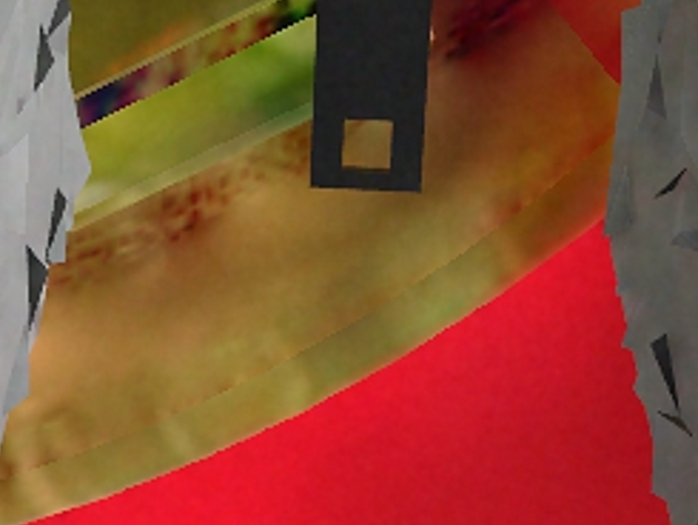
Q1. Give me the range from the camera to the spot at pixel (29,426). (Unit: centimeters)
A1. Approximately 12.0 cm.

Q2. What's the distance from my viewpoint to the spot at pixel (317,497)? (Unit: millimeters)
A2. It's roughly 152 mm from the lens.

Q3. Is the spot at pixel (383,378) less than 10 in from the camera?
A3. yes

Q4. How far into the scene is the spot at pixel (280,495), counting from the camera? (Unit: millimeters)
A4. That's 152 mm.

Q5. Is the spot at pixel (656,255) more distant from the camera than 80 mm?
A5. no

